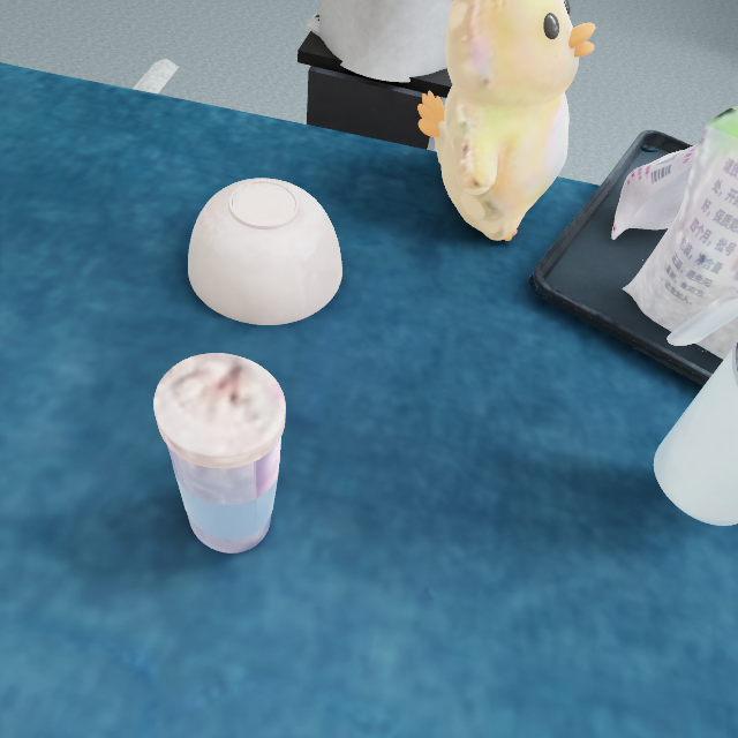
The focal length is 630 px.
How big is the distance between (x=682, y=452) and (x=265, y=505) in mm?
222

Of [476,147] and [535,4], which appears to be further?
[476,147]

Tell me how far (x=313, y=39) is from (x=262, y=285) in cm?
38.9

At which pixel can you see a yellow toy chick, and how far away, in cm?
[517,160], 46.8 cm

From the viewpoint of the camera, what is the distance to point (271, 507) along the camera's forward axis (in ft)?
1.081

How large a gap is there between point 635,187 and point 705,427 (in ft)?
0.908

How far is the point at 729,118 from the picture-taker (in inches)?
16.80

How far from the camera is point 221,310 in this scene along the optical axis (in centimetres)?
44.4

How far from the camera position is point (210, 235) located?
0.425 meters

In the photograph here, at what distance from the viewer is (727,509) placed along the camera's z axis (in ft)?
1.092

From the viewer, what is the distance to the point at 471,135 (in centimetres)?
45.6

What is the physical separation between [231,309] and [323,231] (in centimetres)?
8.5

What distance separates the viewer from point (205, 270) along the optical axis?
1.419ft

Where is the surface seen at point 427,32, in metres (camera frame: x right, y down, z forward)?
(0.058, -0.337, 0.629)

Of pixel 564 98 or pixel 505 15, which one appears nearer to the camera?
pixel 505 15

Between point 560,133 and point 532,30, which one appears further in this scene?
point 560,133

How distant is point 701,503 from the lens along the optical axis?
13.40 inches

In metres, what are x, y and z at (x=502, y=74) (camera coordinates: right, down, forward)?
(0.091, -0.200, 0.427)
